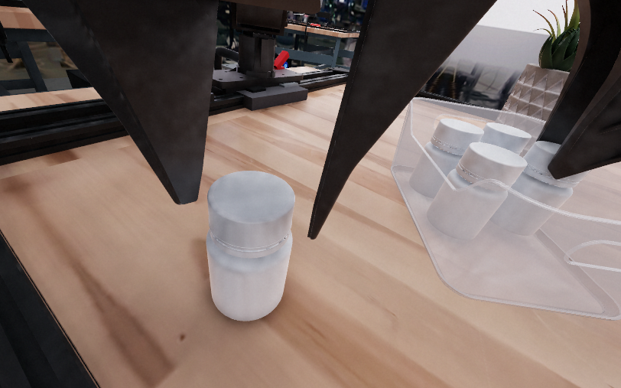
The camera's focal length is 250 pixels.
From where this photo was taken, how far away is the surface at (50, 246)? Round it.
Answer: ~6 in
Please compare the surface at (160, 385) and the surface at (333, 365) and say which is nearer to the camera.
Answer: The surface at (160, 385)
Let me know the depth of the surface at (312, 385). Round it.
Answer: ~5 in
